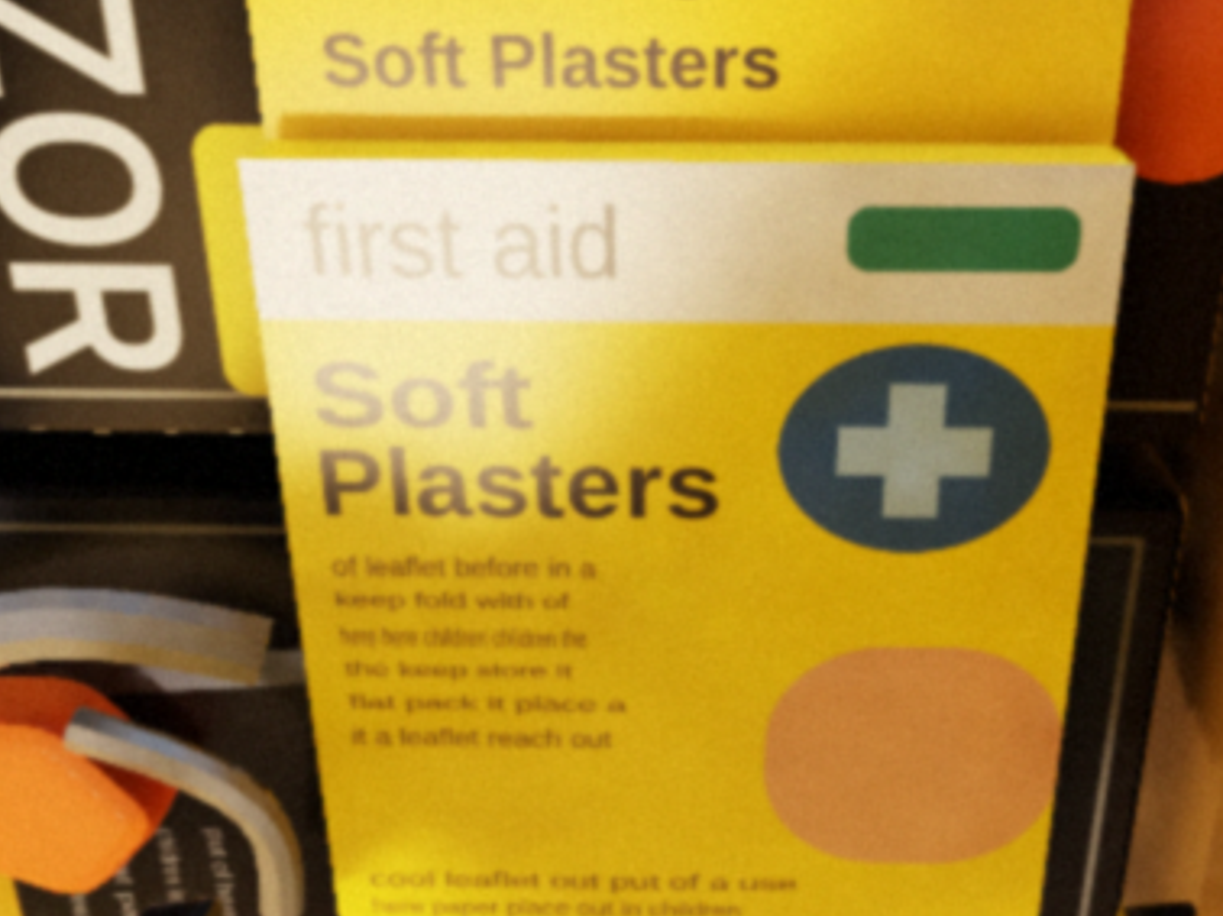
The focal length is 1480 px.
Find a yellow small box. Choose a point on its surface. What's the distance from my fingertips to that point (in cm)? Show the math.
Where the fingertips would meet: pixel (674, 897), depth: about 15.4 cm
Yellow small box: pixel (681, 150), depth: about 13.0 cm
Ahead = object depth - fingertip depth = 13.0 - 15.4 = -2.4 cm
Right of the fingertips: about 0.1 cm
Down from the fingertips: about -7.1 cm
Straight-line distance = sqrt(ahead^2 + right^2 + down^2) = sqrt((-2.4)^2 + 0.1^2 + (-7.1)^2) = 7.5 cm
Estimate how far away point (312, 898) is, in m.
0.193
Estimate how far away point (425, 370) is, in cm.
13.4
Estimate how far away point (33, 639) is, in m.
0.152
